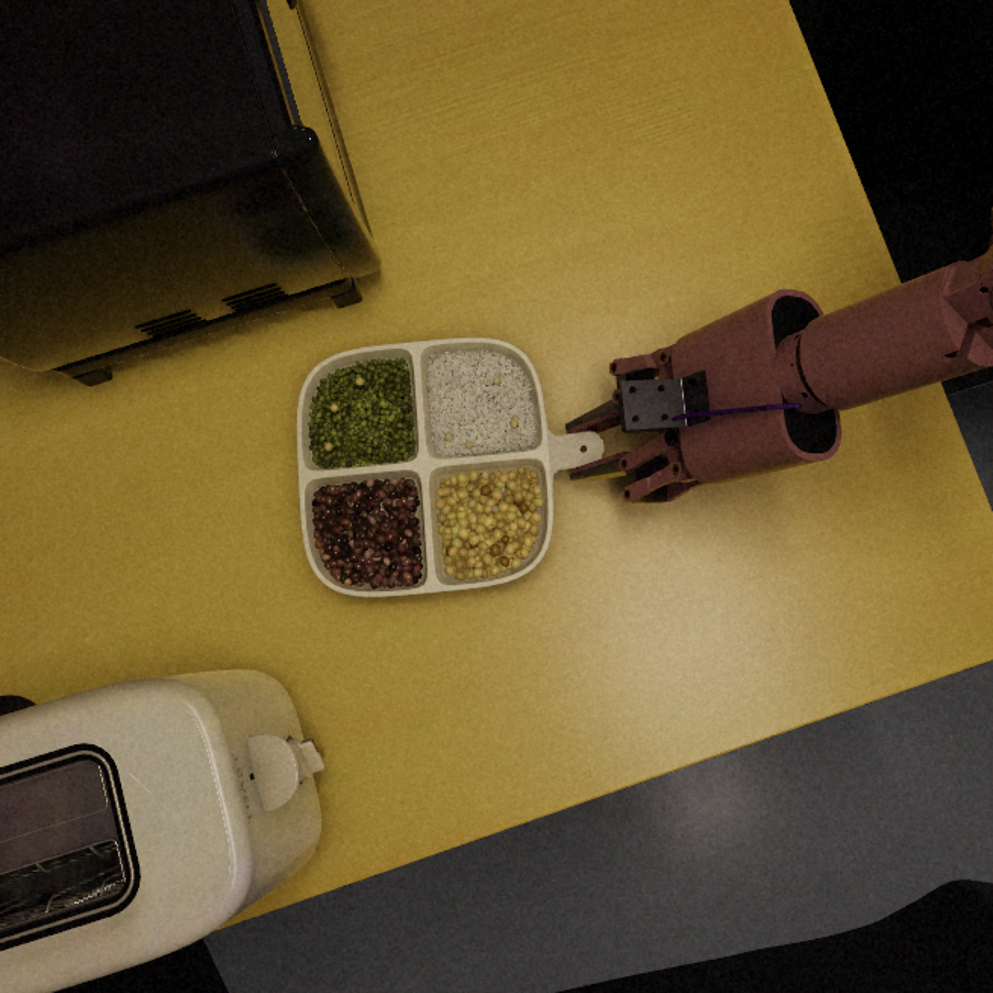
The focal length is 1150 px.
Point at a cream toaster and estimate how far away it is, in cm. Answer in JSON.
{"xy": [202, 795], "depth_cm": 56.8}
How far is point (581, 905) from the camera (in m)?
1.415
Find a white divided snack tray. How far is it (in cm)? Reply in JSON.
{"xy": [552, 447], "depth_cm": 74.0}
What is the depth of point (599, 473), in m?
0.711
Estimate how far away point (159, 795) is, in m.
0.567
